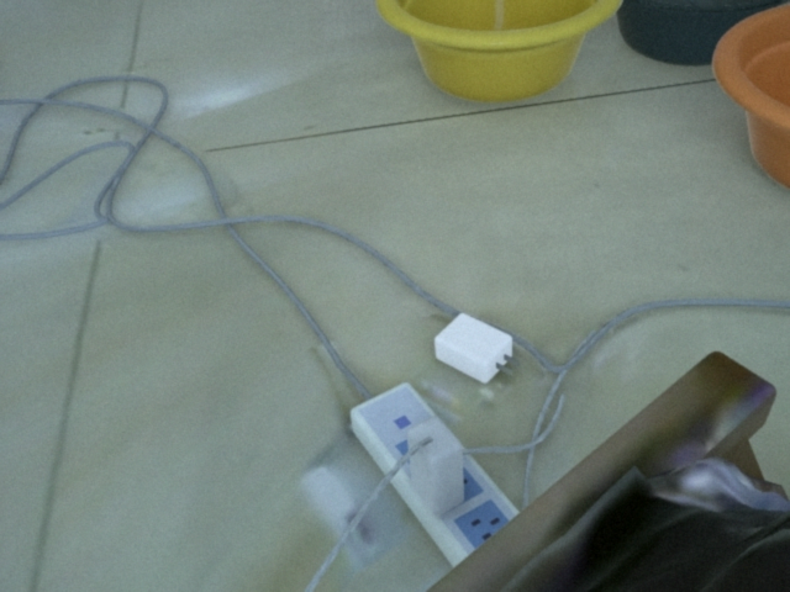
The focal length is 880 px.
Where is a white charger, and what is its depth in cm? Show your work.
Pixel: (480, 345)
Opposite edges: (441, 331), (505, 363)
Apparent size = √((505 − 441)² + (363 − 331)²) = 72 px
True size ≈ 6.1 cm
Distance = focal length × true size / apparent size = 880 × 6.1 / 72 = 74.6 cm
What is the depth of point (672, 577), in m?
0.246
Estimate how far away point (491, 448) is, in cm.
66.2
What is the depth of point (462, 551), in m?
0.594
